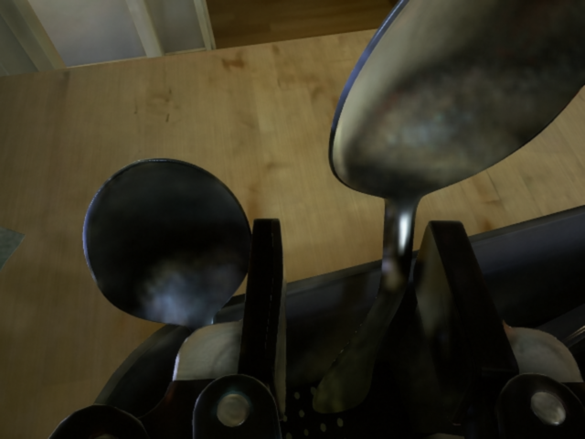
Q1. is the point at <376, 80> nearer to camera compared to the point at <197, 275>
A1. Yes.

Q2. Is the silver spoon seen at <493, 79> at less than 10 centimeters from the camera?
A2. Yes.

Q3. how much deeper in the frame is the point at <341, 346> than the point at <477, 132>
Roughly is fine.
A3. Roughly 8 centimeters.

